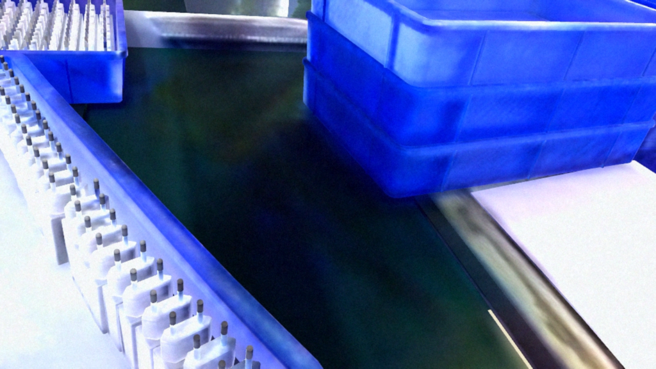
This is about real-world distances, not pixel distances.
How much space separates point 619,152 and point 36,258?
29.19 inches

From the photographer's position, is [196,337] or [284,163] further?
[284,163]

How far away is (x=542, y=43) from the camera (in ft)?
1.93

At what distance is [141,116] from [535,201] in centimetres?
53.6

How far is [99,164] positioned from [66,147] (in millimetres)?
112

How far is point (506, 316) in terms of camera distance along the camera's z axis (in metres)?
0.49

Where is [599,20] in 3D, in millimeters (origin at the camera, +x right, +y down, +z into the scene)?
(415, -251, 816)

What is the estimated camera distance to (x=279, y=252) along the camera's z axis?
53.3 centimetres

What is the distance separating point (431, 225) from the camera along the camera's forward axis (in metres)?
0.60

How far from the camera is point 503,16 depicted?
2.892 ft

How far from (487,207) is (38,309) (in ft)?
1.56

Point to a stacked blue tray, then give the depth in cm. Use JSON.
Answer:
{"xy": [603, 99], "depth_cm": 68.3}

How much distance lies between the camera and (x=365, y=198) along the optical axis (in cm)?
63.8

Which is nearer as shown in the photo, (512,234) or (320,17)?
(512,234)

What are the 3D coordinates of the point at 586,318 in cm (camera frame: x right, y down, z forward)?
(23.7, 12.3, 49.0)

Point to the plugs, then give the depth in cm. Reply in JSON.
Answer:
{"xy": [107, 30], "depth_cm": 80.4}

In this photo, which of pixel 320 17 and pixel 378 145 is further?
pixel 320 17

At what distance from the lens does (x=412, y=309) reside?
489 mm

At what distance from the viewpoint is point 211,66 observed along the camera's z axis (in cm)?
94.0
